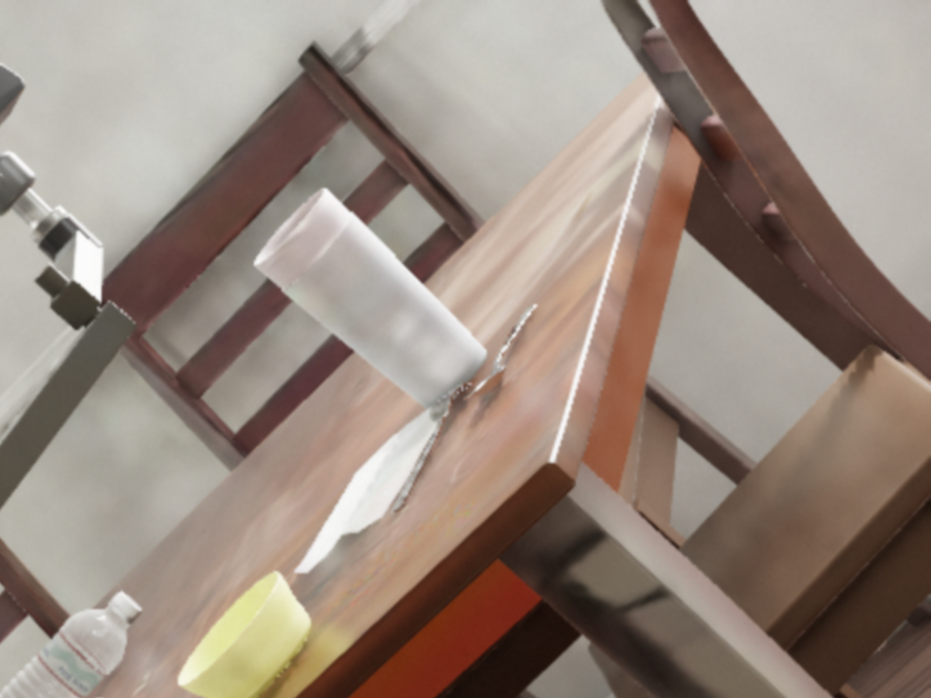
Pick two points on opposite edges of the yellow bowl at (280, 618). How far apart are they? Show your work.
Physical span ≈ 10.5 cm
Opposite edges: (201, 695), (295, 600)
Apparent span = √((295 − 201)² + (695 − 600)²) = 134 px
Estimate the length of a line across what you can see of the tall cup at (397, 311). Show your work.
Physical span ≈ 7.9 cm
Opposite edges: (360, 353), (422, 284)
Apparent span = √((422 − 360)² + (353 − 284)²) = 93 px
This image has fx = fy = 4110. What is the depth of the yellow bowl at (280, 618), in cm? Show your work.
Distance from the camera = focal length × physical span ÷ apparent span = 4110 × 10.5 ÷ 134 = 322.1 cm
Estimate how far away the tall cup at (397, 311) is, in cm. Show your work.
Distance from the camera = focal length × physical span ÷ apparent span = 4110 × 7.9 ÷ 93 = 349.1 cm
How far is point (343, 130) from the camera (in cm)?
462.0
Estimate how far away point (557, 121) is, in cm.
457.2
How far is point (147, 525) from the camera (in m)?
4.850
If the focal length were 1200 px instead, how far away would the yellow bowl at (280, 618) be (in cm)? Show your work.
Distance from the camera = focal length × physical span ÷ apparent span = 1200 × 10.5 ÷ 134 = 94.0 cm
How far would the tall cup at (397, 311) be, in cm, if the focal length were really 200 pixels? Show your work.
Distance from the camera = focal length × physical span ÷ apparent span = 200 × 7.9 ÷ 93 = 17.0 cm
